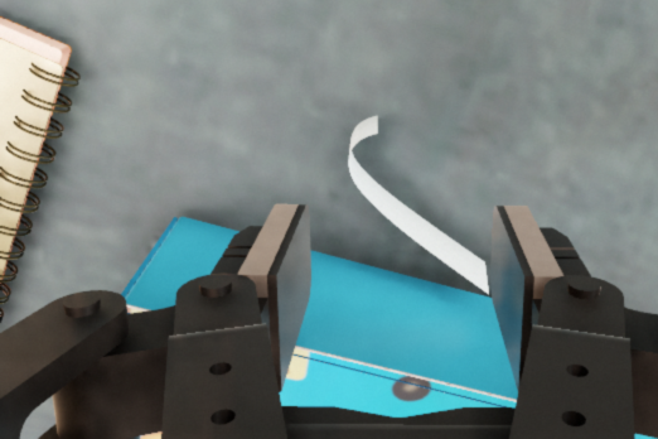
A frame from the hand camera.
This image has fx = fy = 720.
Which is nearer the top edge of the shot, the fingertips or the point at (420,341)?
the fingertips
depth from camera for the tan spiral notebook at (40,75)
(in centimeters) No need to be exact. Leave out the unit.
21
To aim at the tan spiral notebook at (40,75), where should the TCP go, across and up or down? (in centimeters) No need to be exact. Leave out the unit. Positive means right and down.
(-10, -3)
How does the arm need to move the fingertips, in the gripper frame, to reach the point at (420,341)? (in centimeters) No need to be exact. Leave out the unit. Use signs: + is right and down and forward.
(1, 4, 4)
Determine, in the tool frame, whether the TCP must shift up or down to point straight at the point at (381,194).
down
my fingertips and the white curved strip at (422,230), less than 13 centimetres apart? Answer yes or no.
yes
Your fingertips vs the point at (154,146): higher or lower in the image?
lower
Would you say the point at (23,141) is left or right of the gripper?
left
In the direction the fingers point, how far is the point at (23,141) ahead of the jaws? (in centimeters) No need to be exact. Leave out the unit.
6
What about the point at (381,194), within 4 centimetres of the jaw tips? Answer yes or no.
no
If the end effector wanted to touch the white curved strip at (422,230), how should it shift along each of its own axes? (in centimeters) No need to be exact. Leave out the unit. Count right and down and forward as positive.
(1, 2, 7)
